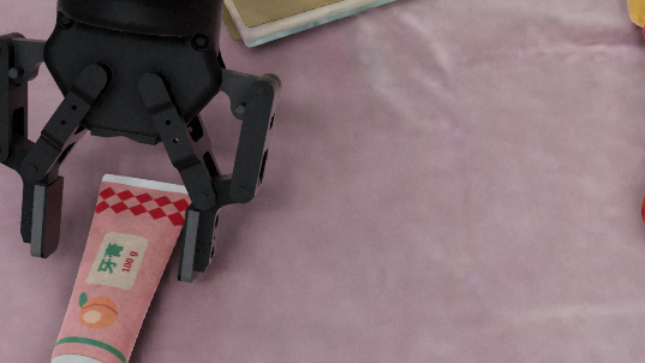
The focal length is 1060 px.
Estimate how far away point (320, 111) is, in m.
0.600
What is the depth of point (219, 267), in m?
0.547
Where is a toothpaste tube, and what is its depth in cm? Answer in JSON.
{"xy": [99, 331], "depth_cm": 49.2}
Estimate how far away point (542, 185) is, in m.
0.583
